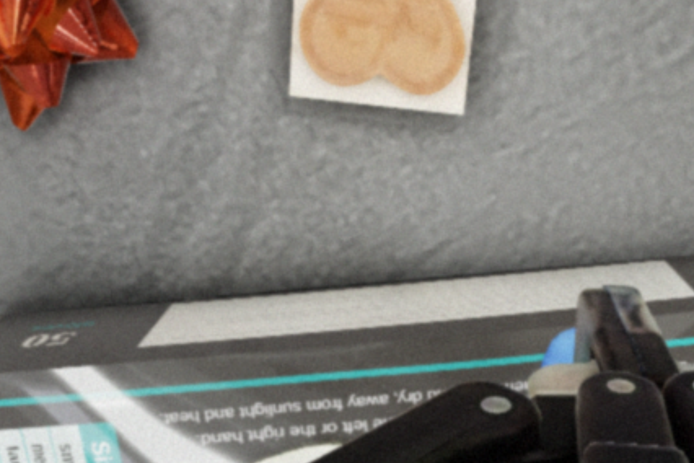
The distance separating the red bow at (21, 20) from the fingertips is 0.178 metres.
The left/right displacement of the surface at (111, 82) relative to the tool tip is 0.133 metres to the left.
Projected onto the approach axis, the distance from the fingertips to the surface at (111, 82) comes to 0.127 metres.
